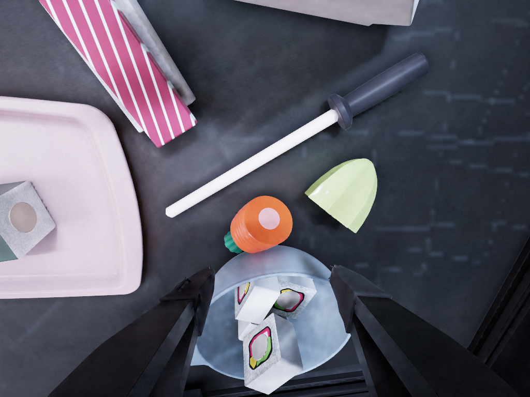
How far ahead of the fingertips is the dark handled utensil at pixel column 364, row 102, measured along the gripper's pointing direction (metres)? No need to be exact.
0.06m
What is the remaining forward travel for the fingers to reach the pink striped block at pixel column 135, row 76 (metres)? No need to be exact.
0.04m
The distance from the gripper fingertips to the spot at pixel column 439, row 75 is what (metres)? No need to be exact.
0.17m
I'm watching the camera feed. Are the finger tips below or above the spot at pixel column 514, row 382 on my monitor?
above
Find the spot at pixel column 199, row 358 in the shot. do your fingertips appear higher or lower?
higher
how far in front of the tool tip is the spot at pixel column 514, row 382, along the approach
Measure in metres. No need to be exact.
0.04m
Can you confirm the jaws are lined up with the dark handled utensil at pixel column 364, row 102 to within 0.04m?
no
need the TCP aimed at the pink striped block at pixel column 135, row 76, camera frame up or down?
up
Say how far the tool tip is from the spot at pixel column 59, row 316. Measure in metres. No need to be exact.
0.22m
